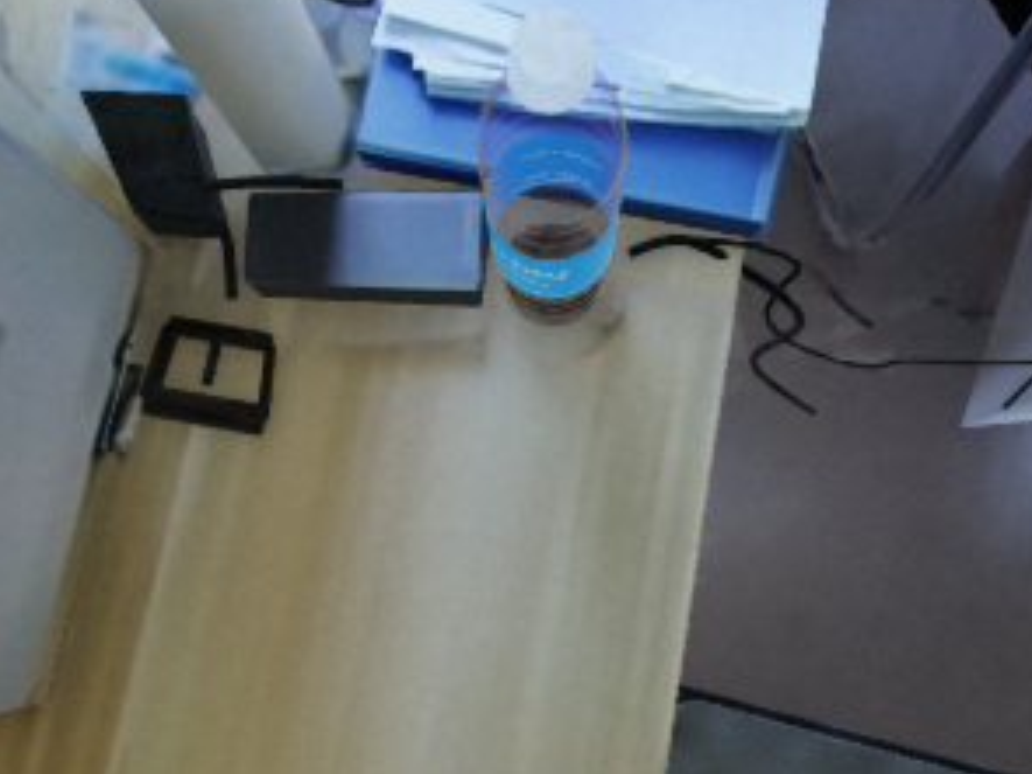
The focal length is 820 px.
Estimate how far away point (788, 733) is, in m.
0.95
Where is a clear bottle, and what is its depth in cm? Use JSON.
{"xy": [557, 229], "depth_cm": 33.1}
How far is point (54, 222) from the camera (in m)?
0.40
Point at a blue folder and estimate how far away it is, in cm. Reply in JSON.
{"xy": [701, 190], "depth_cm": 45.6}
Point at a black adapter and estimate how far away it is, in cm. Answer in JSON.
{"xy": [138, 148], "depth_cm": 48.0}
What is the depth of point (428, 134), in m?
0.47
